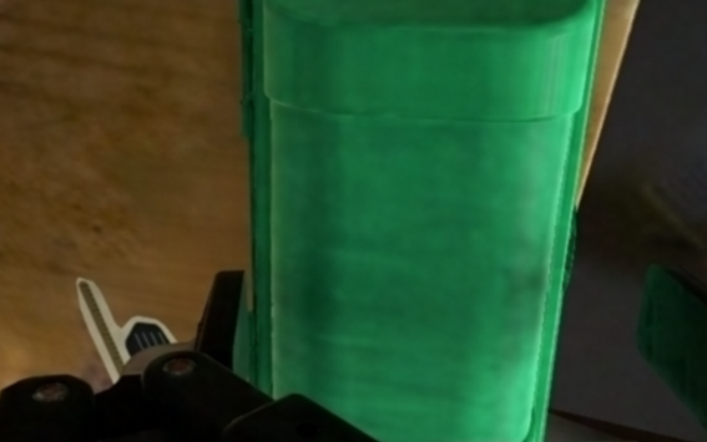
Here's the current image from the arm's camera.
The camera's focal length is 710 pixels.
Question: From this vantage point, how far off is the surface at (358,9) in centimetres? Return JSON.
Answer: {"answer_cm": 13.8}

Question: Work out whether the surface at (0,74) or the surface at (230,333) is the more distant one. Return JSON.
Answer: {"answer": "surface at (0,74)"}

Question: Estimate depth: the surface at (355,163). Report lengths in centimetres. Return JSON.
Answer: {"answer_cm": 14.0}

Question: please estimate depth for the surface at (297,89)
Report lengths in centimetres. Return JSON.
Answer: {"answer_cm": 13.8}

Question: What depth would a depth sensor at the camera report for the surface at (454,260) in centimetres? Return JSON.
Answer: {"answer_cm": 14.4}

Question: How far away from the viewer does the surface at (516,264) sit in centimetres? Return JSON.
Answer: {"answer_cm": 14.6}

